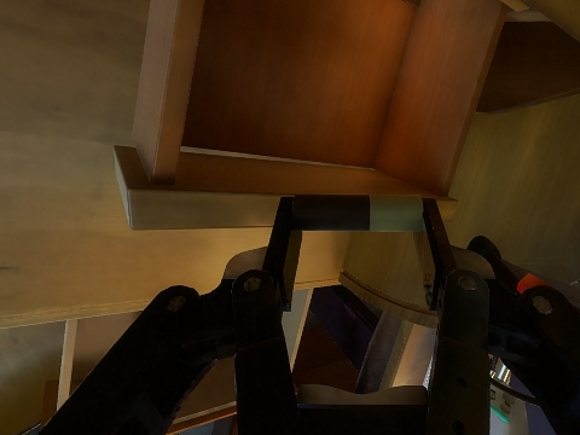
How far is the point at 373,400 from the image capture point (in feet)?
0.273

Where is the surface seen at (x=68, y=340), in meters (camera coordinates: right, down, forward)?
(-0.239, 0.130, 0.496)

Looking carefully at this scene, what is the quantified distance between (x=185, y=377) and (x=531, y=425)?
104.5cm

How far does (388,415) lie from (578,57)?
31.9cm

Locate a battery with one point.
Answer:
[406, 208]

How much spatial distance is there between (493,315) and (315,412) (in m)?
0.053

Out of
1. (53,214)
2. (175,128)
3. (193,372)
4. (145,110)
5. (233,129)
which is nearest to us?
(193,372)

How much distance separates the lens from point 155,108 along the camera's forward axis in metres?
0.160

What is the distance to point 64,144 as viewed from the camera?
353 millimetres

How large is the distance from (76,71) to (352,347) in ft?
2.231

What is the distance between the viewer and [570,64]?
0.246 m

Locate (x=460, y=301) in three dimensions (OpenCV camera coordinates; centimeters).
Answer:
(4.8, 2.1, 9.3)

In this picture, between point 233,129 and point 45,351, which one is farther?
point 45,351

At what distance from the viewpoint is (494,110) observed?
1.016ft

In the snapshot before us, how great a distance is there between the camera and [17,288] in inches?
15.53

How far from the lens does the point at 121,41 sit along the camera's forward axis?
1.086 feet

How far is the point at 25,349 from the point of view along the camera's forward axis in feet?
2.650

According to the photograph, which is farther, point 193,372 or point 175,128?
point 175,128
